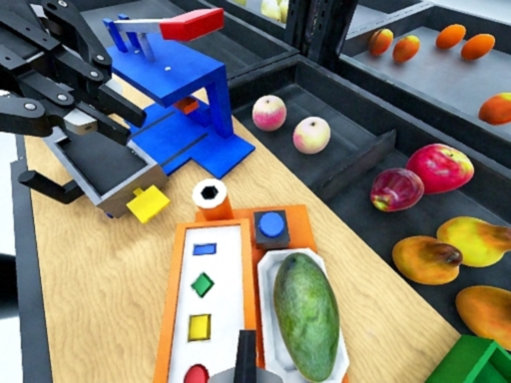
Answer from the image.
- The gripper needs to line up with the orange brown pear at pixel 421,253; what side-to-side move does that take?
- 245 mm to the right
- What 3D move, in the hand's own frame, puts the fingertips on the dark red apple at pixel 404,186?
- 261 mm to the right, 110 mm up, 193 mm forward
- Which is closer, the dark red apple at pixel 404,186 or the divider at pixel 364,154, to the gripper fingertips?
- the dark red apple
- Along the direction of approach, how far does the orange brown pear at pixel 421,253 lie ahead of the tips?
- 145 mm
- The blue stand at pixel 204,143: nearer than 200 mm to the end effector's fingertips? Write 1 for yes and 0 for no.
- 0
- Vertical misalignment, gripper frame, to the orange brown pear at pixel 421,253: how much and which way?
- 10 mm up
